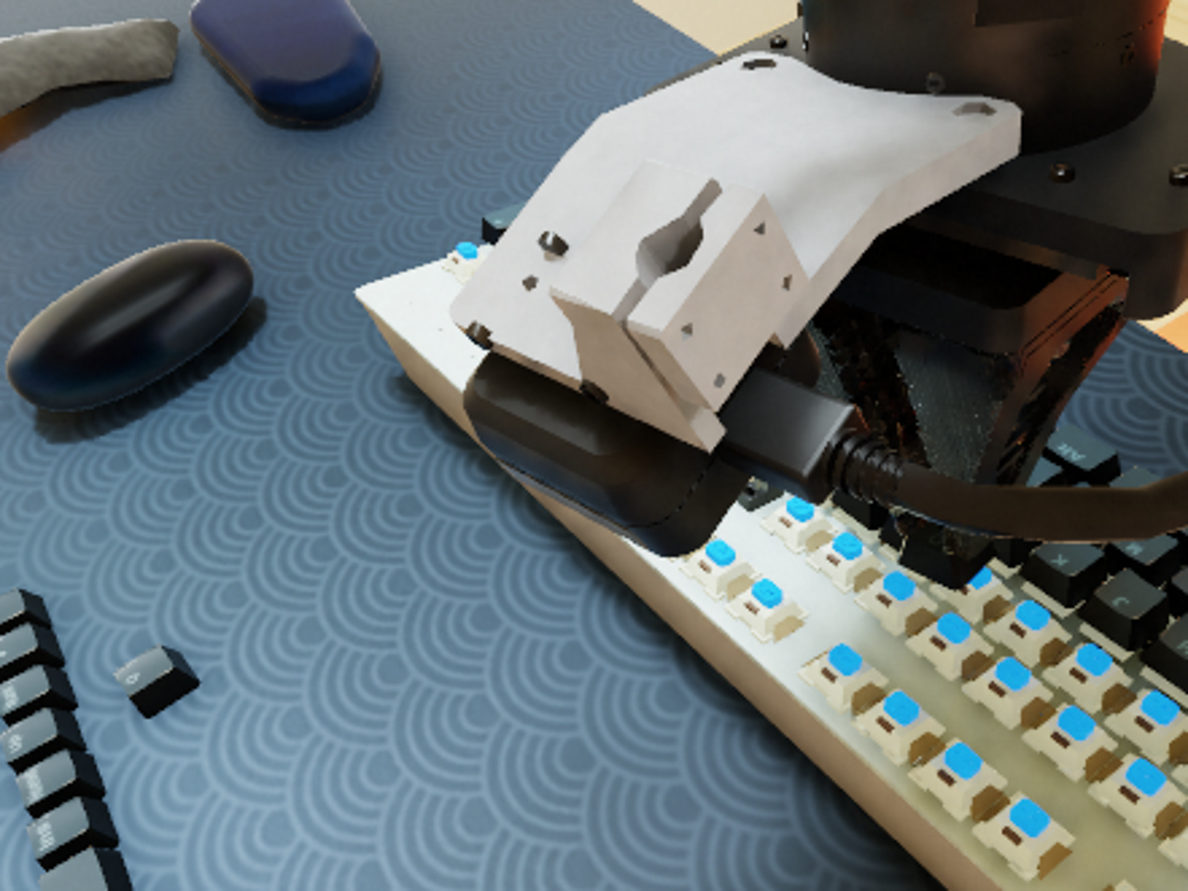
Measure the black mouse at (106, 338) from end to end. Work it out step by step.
True span ≈ 9.5 cm
Endpoints: (16, 390), (247, 258)
Span in the image = √((247 - 16)² + (390 - 258)²) = 266 px
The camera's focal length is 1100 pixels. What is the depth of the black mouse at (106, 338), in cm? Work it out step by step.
Depth = focal length × true span / span in the image = 1100 × 9.5 / 266 = 39.3 cm
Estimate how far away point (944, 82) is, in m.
0.158
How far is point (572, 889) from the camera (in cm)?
27.8
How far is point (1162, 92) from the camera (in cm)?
17.7
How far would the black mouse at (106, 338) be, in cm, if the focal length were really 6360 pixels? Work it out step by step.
Depth = focal length × true span / span in the image = 6360 × 9.5 / 266 = 227.1 cm
